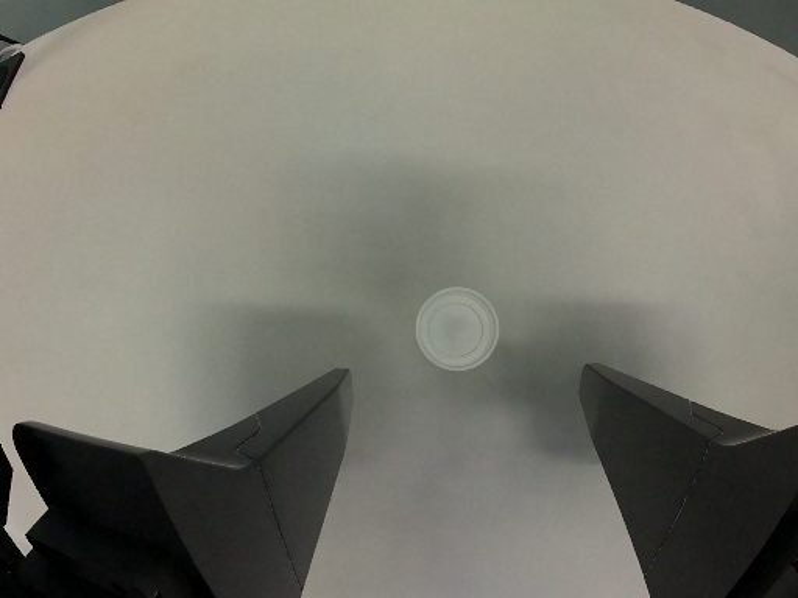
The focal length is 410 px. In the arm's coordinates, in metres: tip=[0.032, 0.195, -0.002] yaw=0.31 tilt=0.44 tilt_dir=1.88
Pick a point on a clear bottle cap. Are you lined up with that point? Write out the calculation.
Clear bottle cap: pixel (449, 338)
Spot straight below the gripper: (457, 375)
Gap right in the image ≈ -0.003 m
Gap up in the image ≈ 0.015 m
Image right, in the arm's axes = (cos(yaw), sin(yaw)) = (cos(0.31), sin(0.31)) = (0.952, 0.305)
Image up, in the arm's axes = (-sin(yaw), cos(yaw)) = (-0.305, 0.952)
Move = gap right * image right + gap up * image up = -0.003 * (0.952, 0.305) + 0.015 * (-0.305, 0.952) = (-0.007, 0.013) m
Target = tip + move = (0.032, 0.195) + (-0.007, 0.013) = (0.025, 0.208) m
Length of the move = sqrt((-0.007)^2 + 0.013^2) = 0.015 m
Lined up (within 0.02 m)? 0.015 < 0.02, so yes
